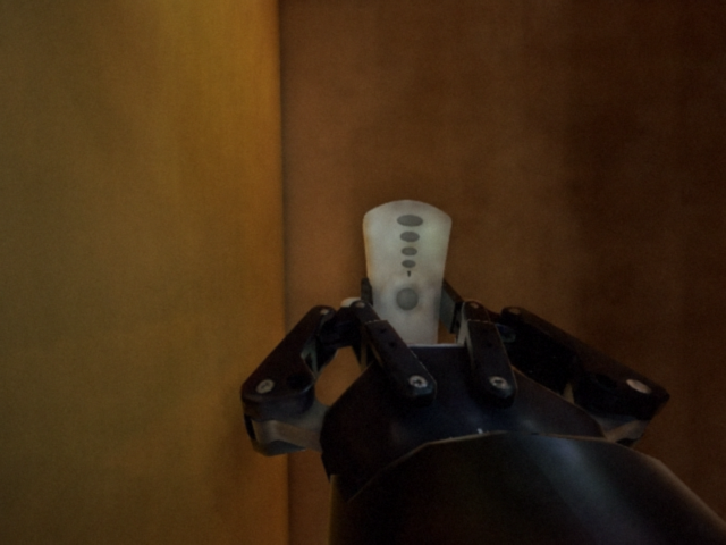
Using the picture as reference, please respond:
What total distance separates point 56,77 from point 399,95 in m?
0.204

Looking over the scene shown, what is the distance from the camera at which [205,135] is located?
96 millimetres

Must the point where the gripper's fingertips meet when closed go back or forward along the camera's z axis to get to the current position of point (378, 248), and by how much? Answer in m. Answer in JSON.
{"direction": "back", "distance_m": 0.021}

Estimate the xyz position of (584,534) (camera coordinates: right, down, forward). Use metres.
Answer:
(0.026, 0.030, 0.027)

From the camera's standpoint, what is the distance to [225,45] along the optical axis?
0.367 ft

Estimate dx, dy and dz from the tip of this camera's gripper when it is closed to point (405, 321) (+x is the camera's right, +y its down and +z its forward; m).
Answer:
(-0.001, 0.019, -0.024)

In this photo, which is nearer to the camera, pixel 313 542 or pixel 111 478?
pixel 111 478

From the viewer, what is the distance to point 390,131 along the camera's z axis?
0.193 m

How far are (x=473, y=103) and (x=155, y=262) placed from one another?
0.242 metres

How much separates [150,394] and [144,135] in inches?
3.02

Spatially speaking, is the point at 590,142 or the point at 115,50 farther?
the point at 590,142

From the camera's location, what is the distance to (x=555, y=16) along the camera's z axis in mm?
194

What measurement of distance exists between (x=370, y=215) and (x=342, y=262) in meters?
0.053

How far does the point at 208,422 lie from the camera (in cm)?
9.4

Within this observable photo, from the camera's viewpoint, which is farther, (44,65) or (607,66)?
(607,66)

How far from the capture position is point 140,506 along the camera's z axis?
65 millimetres

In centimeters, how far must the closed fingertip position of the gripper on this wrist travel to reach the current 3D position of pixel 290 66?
20.6

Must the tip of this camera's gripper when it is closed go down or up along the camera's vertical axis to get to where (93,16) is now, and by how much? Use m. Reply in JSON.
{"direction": "up", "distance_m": 0.074}

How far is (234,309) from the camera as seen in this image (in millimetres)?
115

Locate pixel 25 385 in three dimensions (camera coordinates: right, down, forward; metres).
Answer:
(-0.063, 0.021, 0.043)

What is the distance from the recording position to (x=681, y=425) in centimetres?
19.4

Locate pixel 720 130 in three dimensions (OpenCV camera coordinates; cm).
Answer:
(30.3, -12.0, 19.5)

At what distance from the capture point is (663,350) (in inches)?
7.64

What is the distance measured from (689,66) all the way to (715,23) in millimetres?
43
